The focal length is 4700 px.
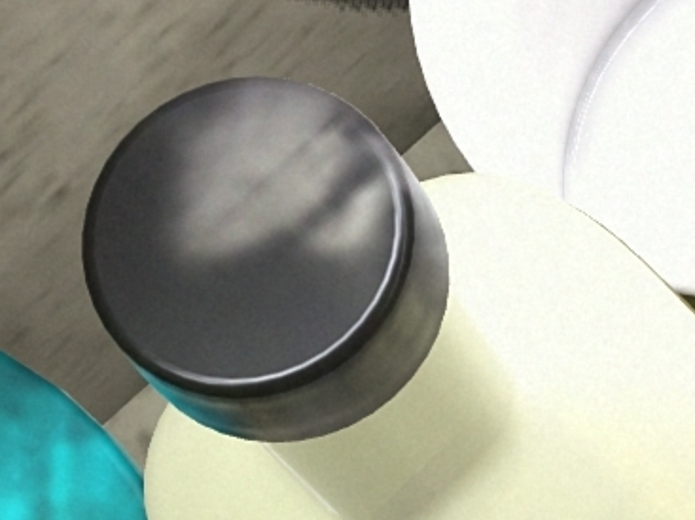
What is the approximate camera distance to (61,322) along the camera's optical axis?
646 millimetres

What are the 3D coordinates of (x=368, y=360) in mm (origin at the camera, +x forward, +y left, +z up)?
(409, -2, -9)

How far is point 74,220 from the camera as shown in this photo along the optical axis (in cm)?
62.3

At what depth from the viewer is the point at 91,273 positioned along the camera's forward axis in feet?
1.348

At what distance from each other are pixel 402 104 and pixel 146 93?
0.239 feet

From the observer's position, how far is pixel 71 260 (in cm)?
63.2

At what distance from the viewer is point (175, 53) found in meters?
0.605

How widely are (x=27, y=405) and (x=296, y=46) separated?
109 mm

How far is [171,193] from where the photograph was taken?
41.1 centimetres

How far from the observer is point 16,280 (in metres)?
0.624

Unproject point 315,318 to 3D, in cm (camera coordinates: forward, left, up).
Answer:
(40.6, 0.3, -0.5)

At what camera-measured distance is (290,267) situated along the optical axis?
0.407 metres

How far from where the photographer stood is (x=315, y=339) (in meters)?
0.405

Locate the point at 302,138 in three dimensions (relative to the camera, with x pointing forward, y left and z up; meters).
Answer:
(0.410, 0.004, 0.011)
